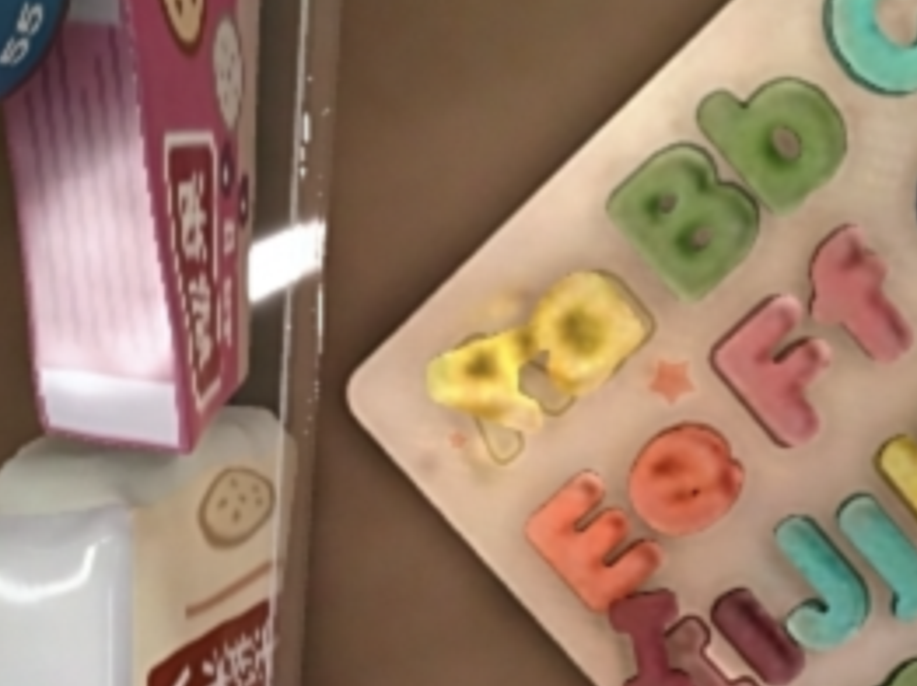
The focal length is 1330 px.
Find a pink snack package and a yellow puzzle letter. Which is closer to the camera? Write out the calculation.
Pink snack package: at (148, 8), depth ≈ 25.9 cm
Yellow puzzle letter: at (491, 376), depth ≈ 34.3 cm
Compare the depths: 25.9 < 34.3
Closer: pink snack package
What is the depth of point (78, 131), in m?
0.257
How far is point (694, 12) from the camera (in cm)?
33.1
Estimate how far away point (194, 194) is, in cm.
28.7
